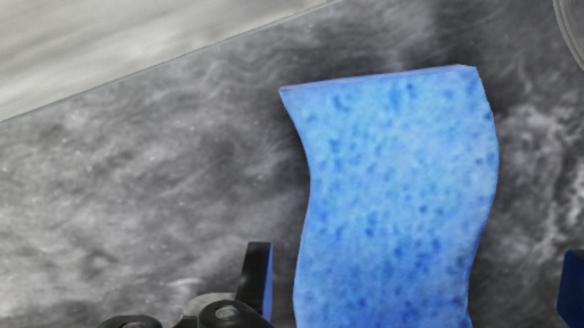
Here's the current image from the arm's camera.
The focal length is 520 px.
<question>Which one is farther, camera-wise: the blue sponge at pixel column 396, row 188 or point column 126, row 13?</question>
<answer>point column 126, row 13</answer>
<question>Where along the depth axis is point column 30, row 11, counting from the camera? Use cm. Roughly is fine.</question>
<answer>104 cm</answer>
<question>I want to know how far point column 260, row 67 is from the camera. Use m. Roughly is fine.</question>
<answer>0.20 m</answer>
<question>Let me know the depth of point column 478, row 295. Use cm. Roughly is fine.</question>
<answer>23 cm</answer>
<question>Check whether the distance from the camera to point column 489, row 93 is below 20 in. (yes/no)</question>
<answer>yes</answer>
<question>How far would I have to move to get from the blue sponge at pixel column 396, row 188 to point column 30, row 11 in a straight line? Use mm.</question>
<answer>1073 mm</answer>
